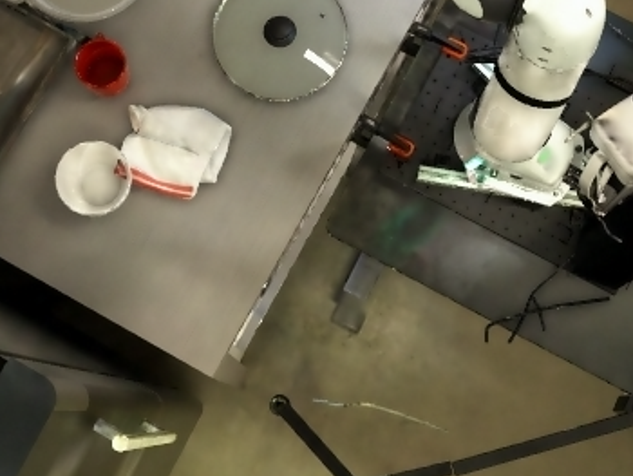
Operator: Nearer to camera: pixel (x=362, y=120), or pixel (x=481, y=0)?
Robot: pixel (x=481, y=0)
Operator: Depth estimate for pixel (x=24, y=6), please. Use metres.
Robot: 2.12
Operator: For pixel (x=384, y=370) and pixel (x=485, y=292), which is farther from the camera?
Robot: pixel (x=384, y=370)
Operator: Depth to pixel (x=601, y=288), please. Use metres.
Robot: 2.01
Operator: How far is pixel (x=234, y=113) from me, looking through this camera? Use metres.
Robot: 2.10
